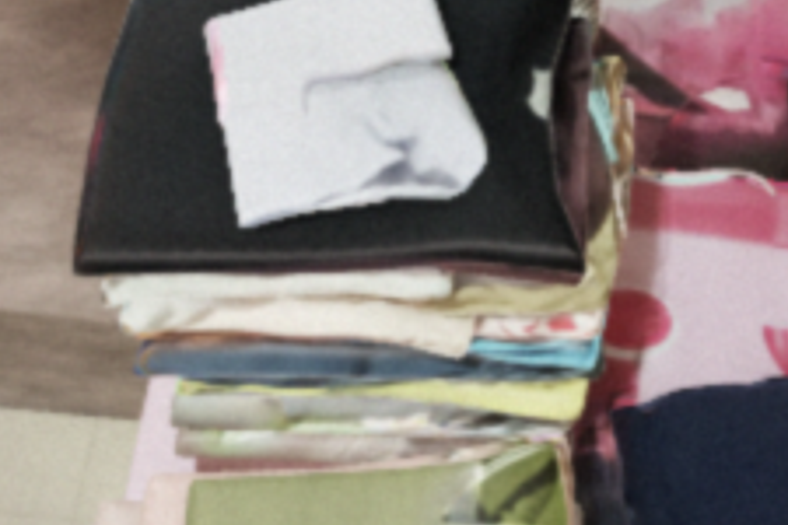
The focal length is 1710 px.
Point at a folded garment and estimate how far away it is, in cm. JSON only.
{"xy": [313, 96], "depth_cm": 107.5}
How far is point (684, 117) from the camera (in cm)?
202.6
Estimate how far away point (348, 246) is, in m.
1.065
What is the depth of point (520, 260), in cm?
106.4
